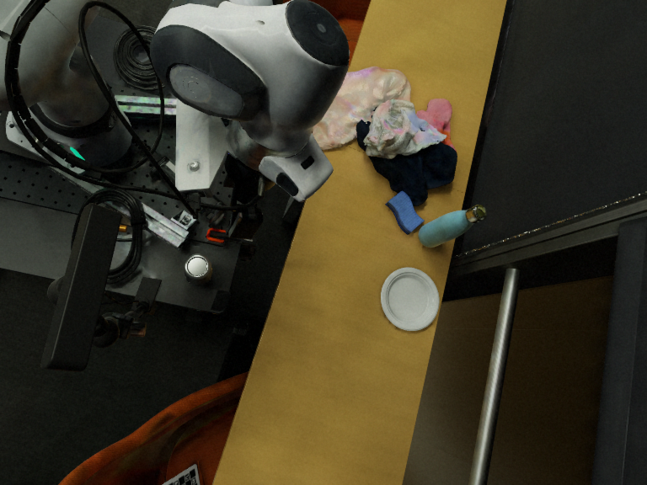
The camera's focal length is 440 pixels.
> Find the depth of the light blue water bottle at (446, 223).
(A) 197.2 cm
(B) 350.7 cm
(C) 110.9 cm
(D) 623.8 cm
(C)
> I'd like the distance from the camera to the crumpled whitish cloth at (386, 138).
(A) 114.6 cm
(B) 244.7 cm
(A)
> Please estimate how far the light blue water bottle at (446, 223) lies from the surface at (34, 203).
(A) 92.4 cm
(B) 13.5 cm
(C) 25.6 cm
(D) 48.6 cm
(A)
> How far back from the lens is the white plate at (401, 287)?
(A) 121.7 cm
(B) 59.5 cm
(A)
> Please compute the straight-line distance between the white plate at (401, 287) and the blue sponge at (406, 206).
(A) 15.2 cm
(B) 23.2 cm
(B)
